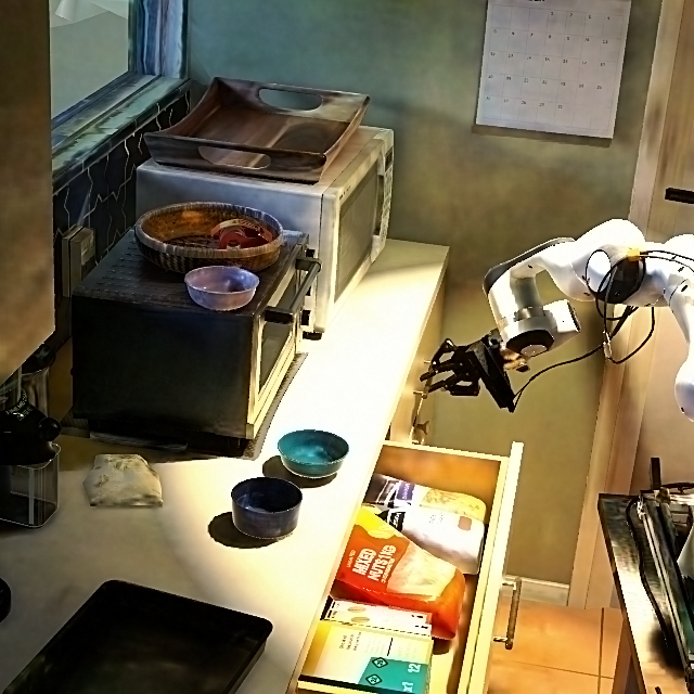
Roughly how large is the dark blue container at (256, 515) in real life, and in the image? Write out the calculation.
Actual span ≈ 10.3 cm
Edges: (232, 508), (301, 508)
Span in the image = 301 - 232 = 69 px
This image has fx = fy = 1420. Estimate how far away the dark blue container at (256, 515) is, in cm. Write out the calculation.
Depth = focal length · actual span / span in the image = 1420 · 10.3 / 69 = 212.0 cm
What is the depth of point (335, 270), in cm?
272.7
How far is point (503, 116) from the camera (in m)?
3.146
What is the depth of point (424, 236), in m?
3.318
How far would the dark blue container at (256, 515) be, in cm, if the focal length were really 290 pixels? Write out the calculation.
Depth = focal length · actual span / span in the image = 290 · 10.3 / 69 = 43.3 cm
